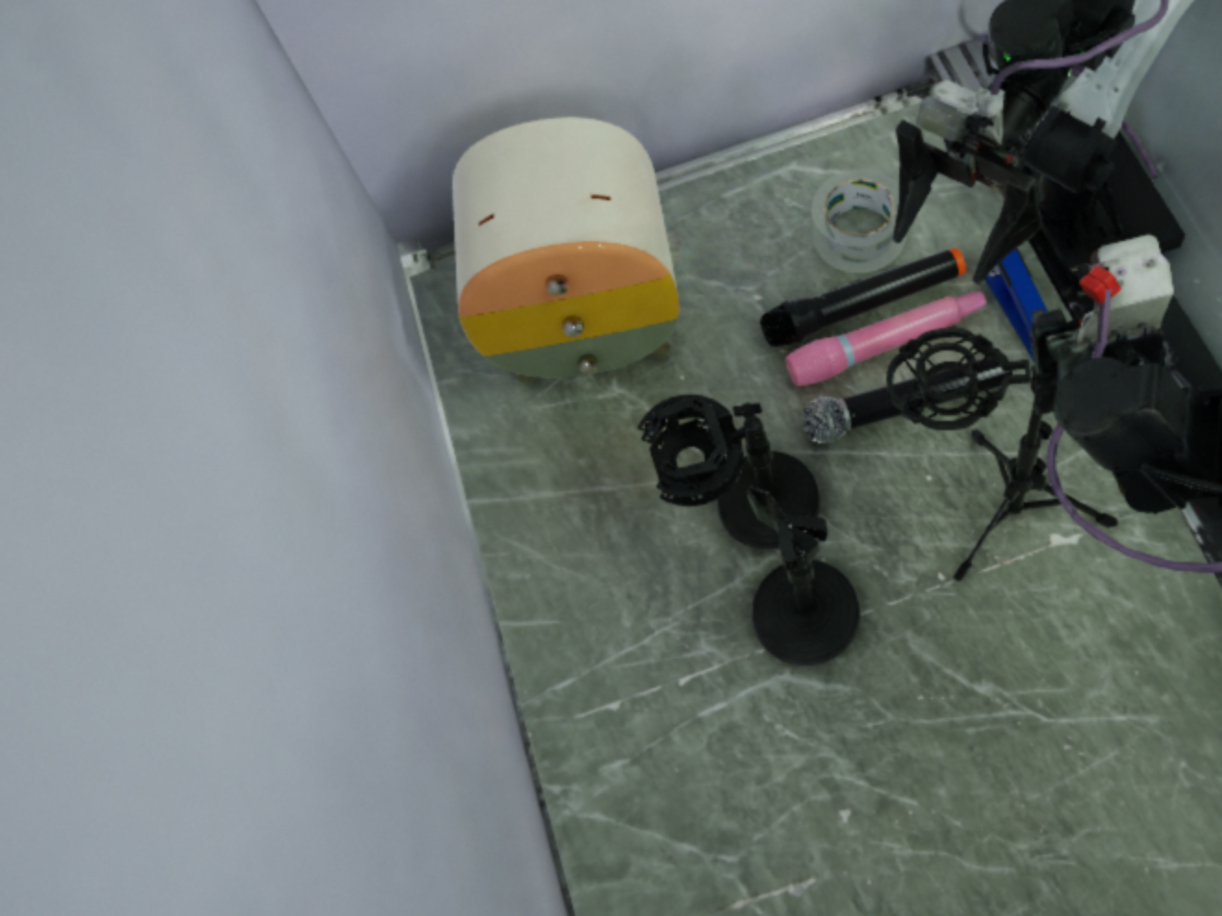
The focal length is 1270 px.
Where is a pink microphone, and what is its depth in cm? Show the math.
Position in the image: (835, 358)
Edge pixels: (788, 374), (980, 291)
Span in the image = sqrt((980 - 788)**2 + (374 - 291)**2) = 209 px
Physical span ~ 24.0 cm
Distance = focal length * physical span / span in the image = 1270 * 24.0 / 209 = 145.8 cm
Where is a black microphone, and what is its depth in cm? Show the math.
Position in the image: (916, 277)
Edge pixels: (816, 313), (964, 257)
Span in the image = sqrt((964 - 816)**2 + (313 - 257)**2) = 158 px
Physical span ~ 18.3 cm
Distance = focal length * physical span / span in the image = 1270 * 18.3 / 158 = 147.1 cm
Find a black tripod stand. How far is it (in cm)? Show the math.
Position in the image: (907, 410)
Edge pixels: (896, 406), (1001, 350)
Span in the image = sqrt((1001 - 896)**2 + (406 - 350)**2) = 119 px
Physical span ~ 10.1 cm
Distance = focal length * physical span / span in the image = 1270 * 10.1 / 119 = 107.8 cm
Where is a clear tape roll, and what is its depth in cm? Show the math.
Position in the image: (824, 210)
Edge pixels: (850, 170), (864, 272)
Span in the image = sqrt((864 - 850)**2 + (272 - 170)**2) = 103 px
Physical span ~ 12.2 cm
Distance = focal length * physical span / span in the image = 1270 * 12.2 / 103 = 150.4 cm
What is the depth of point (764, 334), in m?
1.441
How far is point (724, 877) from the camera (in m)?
1.201
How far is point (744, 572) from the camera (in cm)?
133.8
